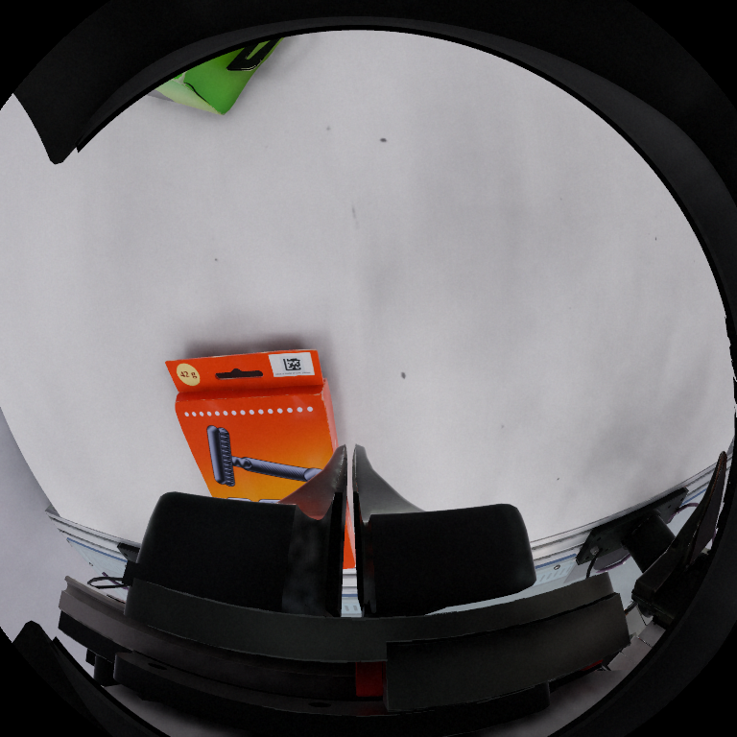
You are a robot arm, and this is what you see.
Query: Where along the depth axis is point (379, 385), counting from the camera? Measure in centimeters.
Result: 19.2 centimeters.
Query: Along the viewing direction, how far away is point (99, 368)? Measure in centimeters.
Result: 18.6 centimeters.
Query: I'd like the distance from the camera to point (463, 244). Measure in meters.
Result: 0.160 meters.
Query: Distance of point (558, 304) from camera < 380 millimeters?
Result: Yes.
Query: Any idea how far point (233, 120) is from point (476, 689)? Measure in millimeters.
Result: 228 millimeters.
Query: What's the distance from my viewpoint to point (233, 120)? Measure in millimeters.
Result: 129 millimeters.
